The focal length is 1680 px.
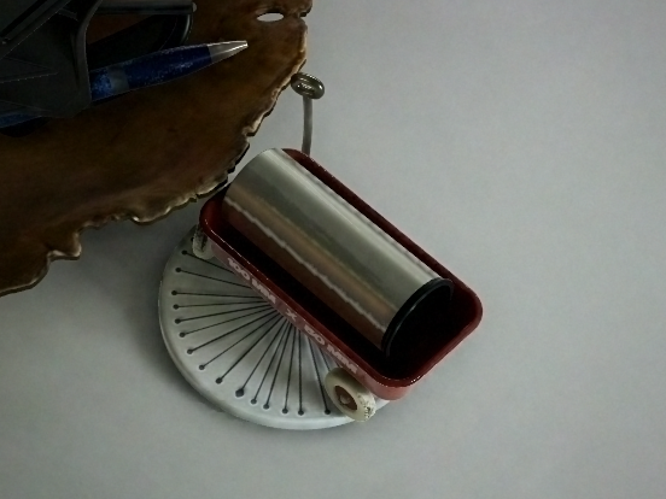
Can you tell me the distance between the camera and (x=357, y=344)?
0.591 metres

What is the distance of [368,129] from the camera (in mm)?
688

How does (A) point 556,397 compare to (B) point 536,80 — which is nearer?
(A) point 556,397

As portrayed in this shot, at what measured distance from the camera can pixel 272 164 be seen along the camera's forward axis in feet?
1.939

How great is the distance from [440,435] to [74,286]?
0.489 feet

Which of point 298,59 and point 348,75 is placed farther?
point 348,75

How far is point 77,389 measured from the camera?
1.998ft

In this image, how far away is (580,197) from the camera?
67.6cm

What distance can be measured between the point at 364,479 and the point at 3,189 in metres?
0.173

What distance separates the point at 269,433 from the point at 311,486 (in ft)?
0.084

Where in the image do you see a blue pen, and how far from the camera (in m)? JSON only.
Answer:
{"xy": [112, 83], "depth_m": 0.595}

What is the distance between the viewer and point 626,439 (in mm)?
614

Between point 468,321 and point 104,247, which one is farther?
point 104,247

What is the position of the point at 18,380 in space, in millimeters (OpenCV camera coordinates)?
(-114, 47, 609)

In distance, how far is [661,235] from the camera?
66.8 centimetres

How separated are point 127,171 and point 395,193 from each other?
4.34 inches

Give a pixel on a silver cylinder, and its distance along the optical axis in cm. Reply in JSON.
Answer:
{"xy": [339, 259], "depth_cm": 57.3}

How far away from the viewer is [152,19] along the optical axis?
65.8 cm

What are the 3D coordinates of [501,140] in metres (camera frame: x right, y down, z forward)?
(0.069, -0.045, 0.690)
